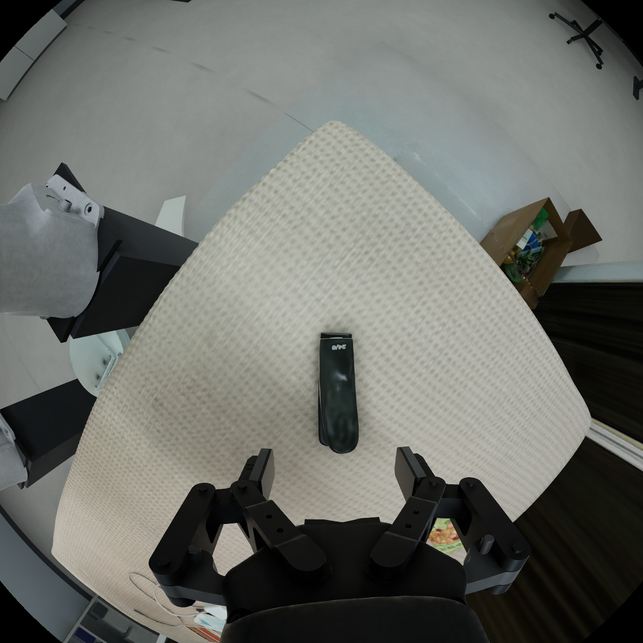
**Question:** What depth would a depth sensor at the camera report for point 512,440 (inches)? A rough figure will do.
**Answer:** 12

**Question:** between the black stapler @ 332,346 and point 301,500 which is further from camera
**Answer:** point 301,500

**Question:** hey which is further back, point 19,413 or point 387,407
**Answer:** point 19,413

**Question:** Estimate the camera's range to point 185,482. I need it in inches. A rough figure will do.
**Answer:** 12

